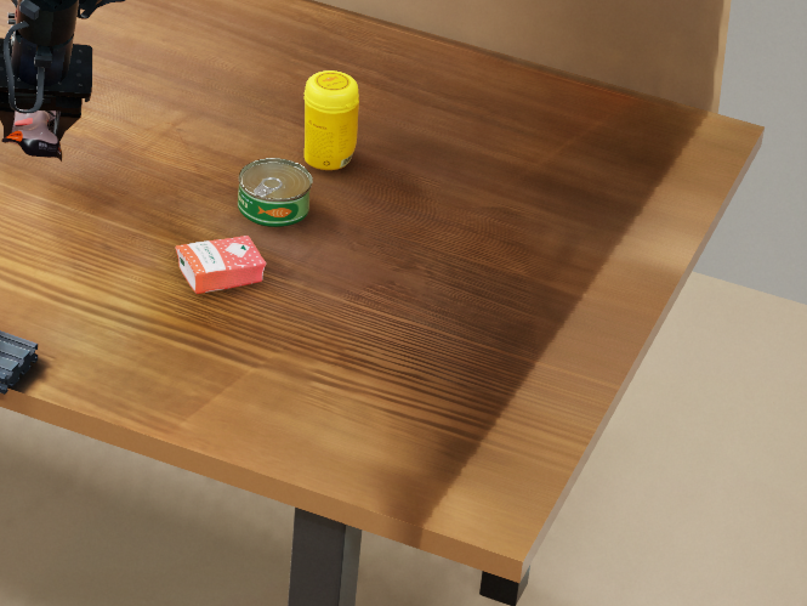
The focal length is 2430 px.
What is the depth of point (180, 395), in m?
2.23
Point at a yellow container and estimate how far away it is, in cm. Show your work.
Pixel: (333, 112)
Edges: (331, 70), (331, 169)
Size in the image = 169 - 70 = 99 px
True size ≈ 10.4 cm
Depth = focal length × true size / size in the image = 2430 × 10.4 / 99 = 255.3 cm
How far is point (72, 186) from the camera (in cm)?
249.9
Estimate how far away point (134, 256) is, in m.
2.40
